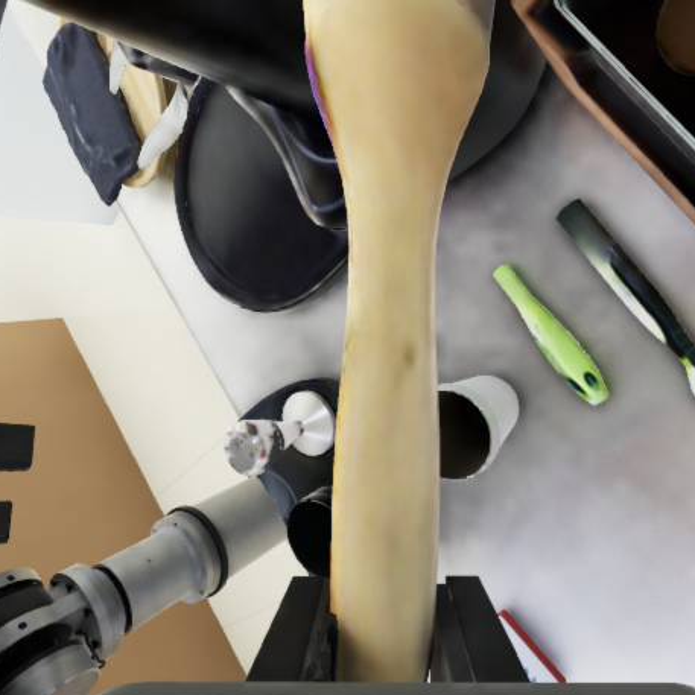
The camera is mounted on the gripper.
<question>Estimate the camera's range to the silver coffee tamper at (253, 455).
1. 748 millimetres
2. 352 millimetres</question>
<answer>2. 352 millimetres</answer>
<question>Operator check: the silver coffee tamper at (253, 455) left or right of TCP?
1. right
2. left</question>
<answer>2. left</answer>
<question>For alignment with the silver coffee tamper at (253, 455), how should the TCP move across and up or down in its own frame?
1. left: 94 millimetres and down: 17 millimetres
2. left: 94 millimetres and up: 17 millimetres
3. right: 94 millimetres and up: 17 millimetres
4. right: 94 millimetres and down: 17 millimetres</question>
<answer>1. left: 94 millimetres and down: 17 millimetres</answer>
